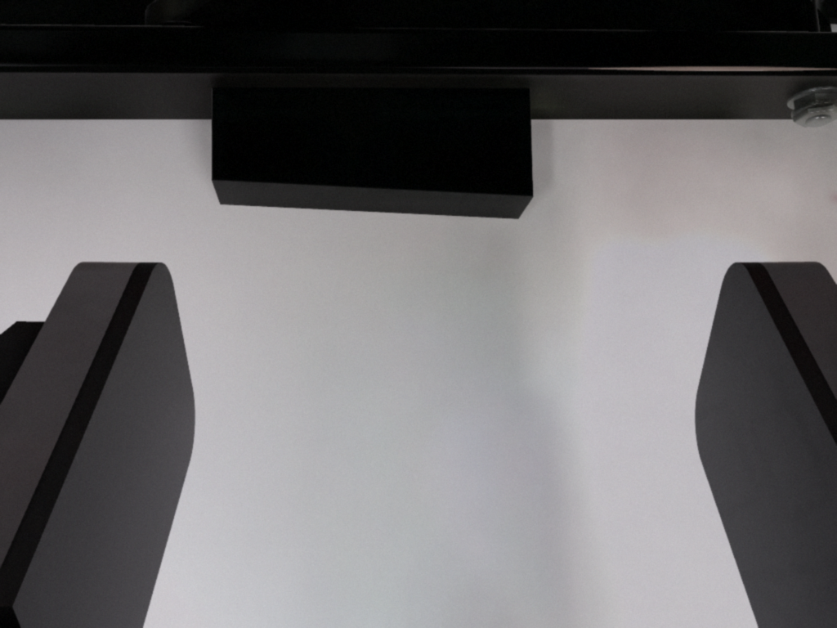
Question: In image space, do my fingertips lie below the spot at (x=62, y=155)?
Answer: yes

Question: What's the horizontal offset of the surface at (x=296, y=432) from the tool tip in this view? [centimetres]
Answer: left 4.7 centimetres

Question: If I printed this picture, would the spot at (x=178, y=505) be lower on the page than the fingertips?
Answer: yes

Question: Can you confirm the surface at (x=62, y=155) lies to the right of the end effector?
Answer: no

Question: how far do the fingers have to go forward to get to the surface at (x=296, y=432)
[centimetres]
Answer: 18.9 centimetres

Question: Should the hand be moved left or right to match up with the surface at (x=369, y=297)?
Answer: left

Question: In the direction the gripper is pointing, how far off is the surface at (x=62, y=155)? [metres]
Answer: 0.260 metres

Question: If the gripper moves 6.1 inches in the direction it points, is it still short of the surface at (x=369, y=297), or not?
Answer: yes

